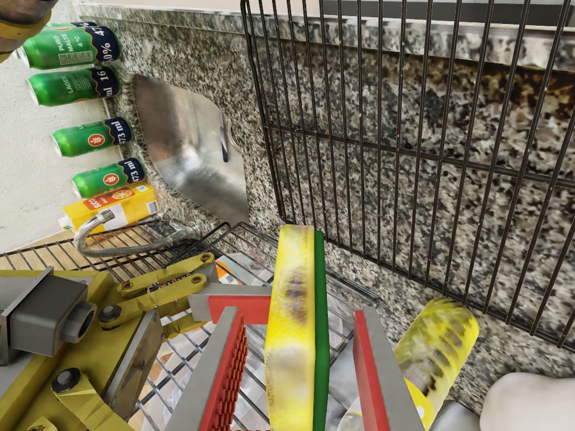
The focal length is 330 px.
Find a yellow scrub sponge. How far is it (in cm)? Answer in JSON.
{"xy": [304, 395], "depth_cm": 10.7}
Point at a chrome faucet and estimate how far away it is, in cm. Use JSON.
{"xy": [85, 251], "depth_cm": 57.5}
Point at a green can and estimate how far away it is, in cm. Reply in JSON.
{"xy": [75, 40], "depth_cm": 59.5}
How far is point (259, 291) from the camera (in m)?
0.19
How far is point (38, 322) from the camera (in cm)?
12.7
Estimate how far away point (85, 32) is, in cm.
60.9
